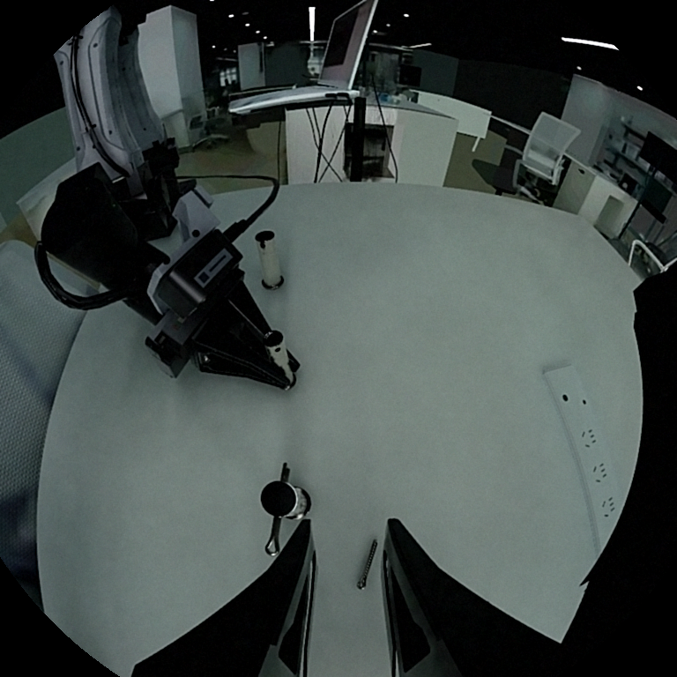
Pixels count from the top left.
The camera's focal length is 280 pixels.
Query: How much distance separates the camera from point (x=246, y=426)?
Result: about 21.1 cm
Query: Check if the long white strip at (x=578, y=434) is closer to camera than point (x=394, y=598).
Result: no
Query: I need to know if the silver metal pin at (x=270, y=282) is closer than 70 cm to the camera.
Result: yes
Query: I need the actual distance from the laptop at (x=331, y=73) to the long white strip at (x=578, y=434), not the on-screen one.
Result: about 86.6 cm
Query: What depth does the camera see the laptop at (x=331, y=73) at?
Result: about 48.0 cm
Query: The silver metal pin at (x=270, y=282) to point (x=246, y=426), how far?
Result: about 15.8 cm
